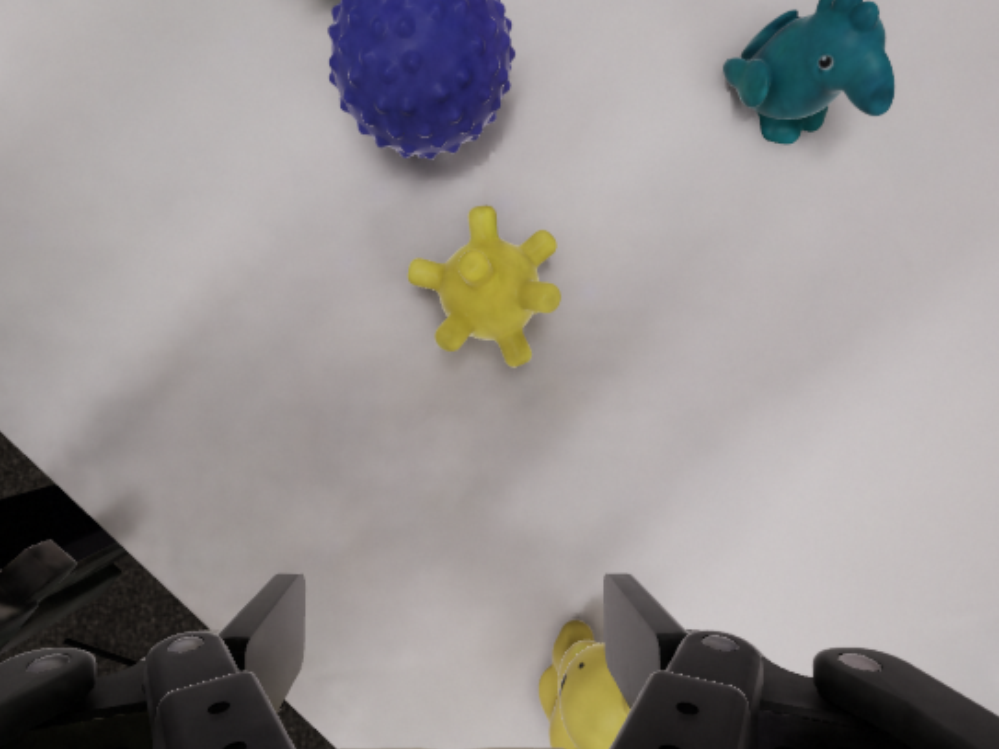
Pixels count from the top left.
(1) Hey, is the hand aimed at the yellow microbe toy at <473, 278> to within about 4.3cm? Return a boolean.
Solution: False
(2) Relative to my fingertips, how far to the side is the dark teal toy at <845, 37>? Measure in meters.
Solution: 0.166m right.
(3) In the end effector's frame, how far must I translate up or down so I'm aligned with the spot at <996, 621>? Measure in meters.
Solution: 0.068m down.
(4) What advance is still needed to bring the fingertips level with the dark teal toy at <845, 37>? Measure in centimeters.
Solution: 8.7cm.
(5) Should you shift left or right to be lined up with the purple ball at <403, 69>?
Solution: Left.
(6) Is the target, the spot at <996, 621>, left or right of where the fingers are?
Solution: Right.
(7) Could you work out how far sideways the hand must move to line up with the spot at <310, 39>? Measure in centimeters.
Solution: 7.8cm left.
